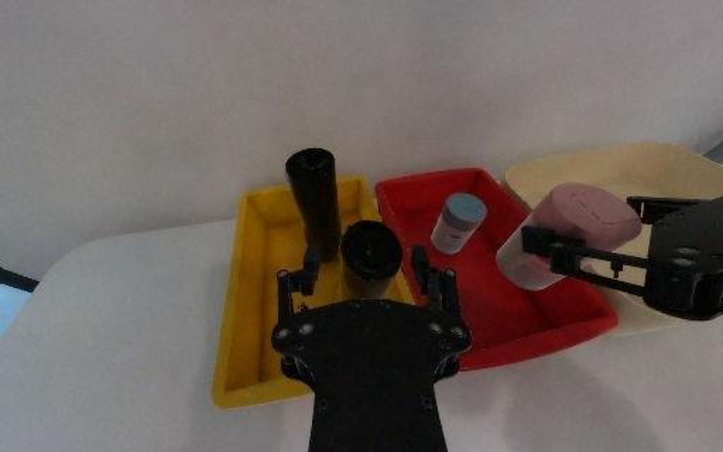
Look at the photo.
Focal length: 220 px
Query: Robot, how far are your fingertips from the jar at (441, 240)?
Result: 185 mm.
Query: Sideways adjustment for the black cylinder at (300, 173)?
Result: 57 mm left.
Query: Report the distance the black cylinder at (300, 173) lies ahead of the fingertips along the gripper's heading.
Result: 64 mm.
Query: If the gripper were to line up with point (593, 86), would it shift left or right?
Result: Right.
